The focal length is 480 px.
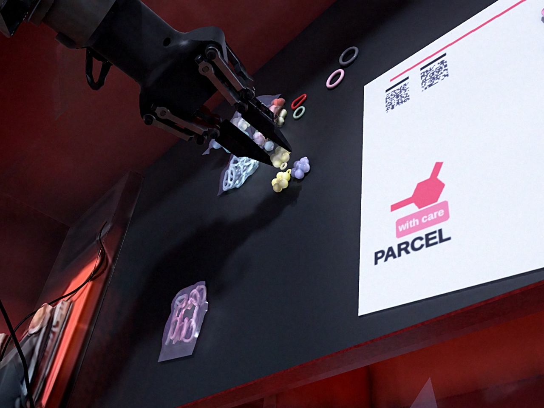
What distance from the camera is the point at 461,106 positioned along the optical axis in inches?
13.63

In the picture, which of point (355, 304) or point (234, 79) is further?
point (234, 79)

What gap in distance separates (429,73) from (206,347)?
309mm

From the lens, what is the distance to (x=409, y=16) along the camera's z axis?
0.468 m

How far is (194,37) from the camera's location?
346mm

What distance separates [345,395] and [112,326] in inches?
12.67

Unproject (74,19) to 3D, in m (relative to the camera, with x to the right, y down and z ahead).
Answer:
(-0.126, -0.118, 0.303)

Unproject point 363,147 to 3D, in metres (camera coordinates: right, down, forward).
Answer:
(0.079, -0.049, 0.410)

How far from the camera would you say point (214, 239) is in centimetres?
53.5

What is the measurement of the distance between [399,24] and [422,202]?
23.2 centimetres

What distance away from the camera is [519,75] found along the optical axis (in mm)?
320

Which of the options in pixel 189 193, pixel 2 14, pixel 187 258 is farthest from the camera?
pixel 189 193

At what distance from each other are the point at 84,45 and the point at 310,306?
24.8 cm

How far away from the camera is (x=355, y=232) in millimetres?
366

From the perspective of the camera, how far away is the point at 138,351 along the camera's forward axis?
1.750 ft

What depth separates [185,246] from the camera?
0.582 metres

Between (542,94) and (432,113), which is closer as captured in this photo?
(542,94)
